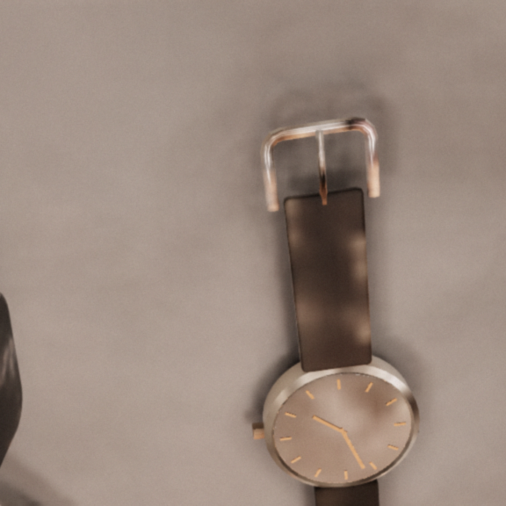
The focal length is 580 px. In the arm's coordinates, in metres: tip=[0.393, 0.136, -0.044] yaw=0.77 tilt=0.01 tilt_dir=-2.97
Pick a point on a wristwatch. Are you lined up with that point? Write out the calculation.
Wristwatch: pixel (326, 439)
Spot straight below the gripper: (243, 191)
Offset right in the image ~ 0.020 m
Offset up in the image ~ -0.056 m
Image right, in the arm's axes = (cos(yaw), sin(yaw)) = (cos(0.77), sin(0.77)) = (0.718, 0.696)
Image up, in the arm's axes = (-sin(yaw), cos(yaw)) = (-0.696, 0.718)
Move = offset right * image right + offset up * image up = 0.020 * (0.718, 0.696) + (-0.056) * (-0.696, 0.718) = (0.053, -0.026) m
Target = tip + move = (0.393, 0.136) + (0.053, -0.026) = (0.446, 0.110) m
Length of the move = sqrt(0.053**2 + (-0.026)**2) = 0.059 m
Lined up (within 0.02 m)? 0.059 >= 0.02, so no
